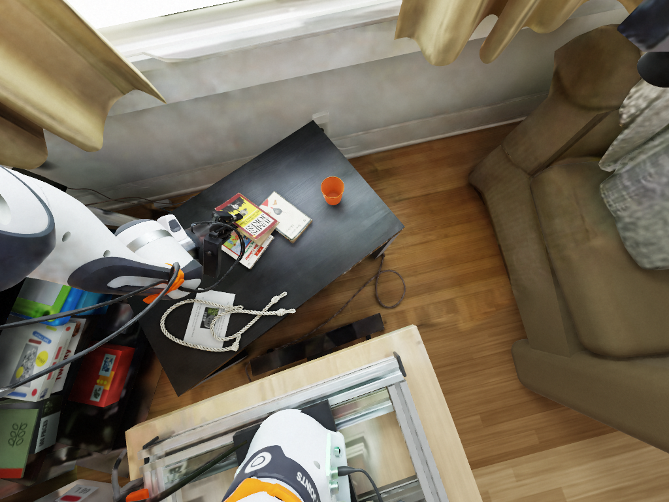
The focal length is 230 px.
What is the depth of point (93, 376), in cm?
100.0
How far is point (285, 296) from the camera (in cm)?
77.0
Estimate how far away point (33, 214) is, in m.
0.152
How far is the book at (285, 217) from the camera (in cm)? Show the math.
Physical size ≈ 18.1 cm
Edge pixels: (264, 200), (303, 232)
Apparent size = √((303 − 264)² + (232 − 200)²) = 50 px
Depth = focal length × physical size / apparent size = 230 × 18.1 / 50 = 83.3 cm
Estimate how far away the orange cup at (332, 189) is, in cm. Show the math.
Physical size ≈ 9.5 cm
Edge pixels: (332, 176), (332, 205)
Apparent size = 205 − 176 = 29 px
Depth = focal length × physical size / apparent size = 230 × 9.5 / 29 = 75.3 cm
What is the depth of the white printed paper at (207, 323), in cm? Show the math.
Physical size ≈ 12.6 cm
Edge pixels: (202, 346), (212, 306)
Apparent size = √((212 − 202)² + (346 − 306)²) = 41 px
Depth = focal length × physical size / apparent size = 230 × 12.6 / 41 = 70.7 cm
